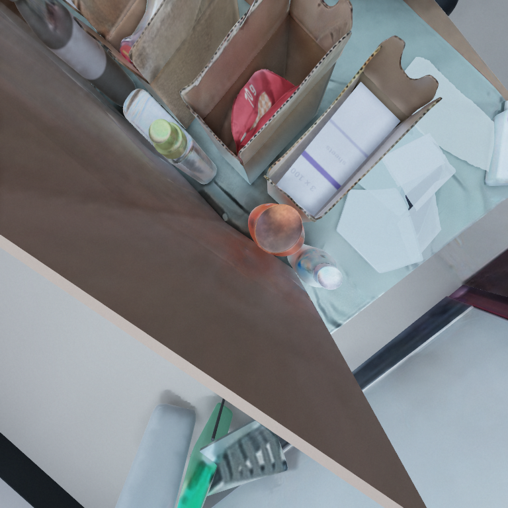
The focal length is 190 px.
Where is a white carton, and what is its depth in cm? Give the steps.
Position in the image: (305, 176)
Edge pixels: (318, 133), (357, 168)
Apparent size = sqrt((357 - 318)**2 + (168 - 133)**2) = 52 px
Actual size ~ 8.8 cm
Distance from the camera = focal length * actual size / apparent size = 190 * 8.8 / 52 = 32.2 cm
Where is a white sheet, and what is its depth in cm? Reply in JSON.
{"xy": [418, 171], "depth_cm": 39.1}
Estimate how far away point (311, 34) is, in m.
0.285
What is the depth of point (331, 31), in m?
0.265
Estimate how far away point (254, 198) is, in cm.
46.3
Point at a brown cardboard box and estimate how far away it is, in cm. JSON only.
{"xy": [305, 49], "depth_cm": 31.5}
